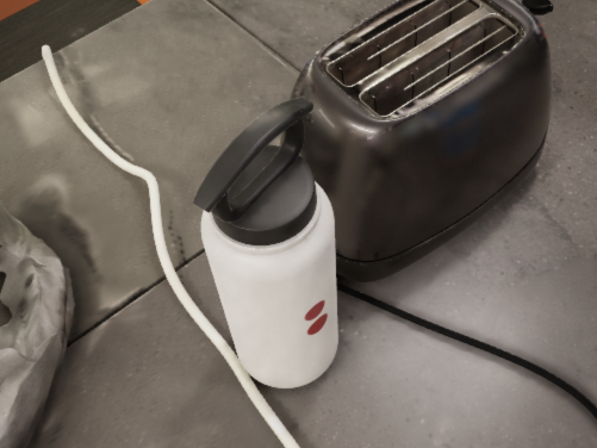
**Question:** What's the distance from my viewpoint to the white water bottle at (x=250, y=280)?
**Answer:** The white water bottle at (x=250, y=280) sits about 47.3 cm away.

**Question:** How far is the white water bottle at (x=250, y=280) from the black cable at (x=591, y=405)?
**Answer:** Around 31.9 cm.

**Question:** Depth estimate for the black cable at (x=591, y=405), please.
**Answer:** Looks like 59.9 cm.

